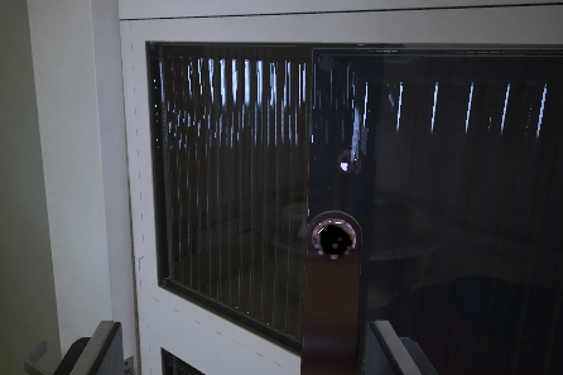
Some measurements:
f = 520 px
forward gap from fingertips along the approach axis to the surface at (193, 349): 21.7 cm.
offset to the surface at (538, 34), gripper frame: 12.2 cm right, 11.1 cm up, 4.3 cm forward.
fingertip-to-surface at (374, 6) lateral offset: 6.6 cm right.
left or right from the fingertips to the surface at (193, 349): Left.
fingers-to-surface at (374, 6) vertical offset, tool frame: 12.8 cm up.
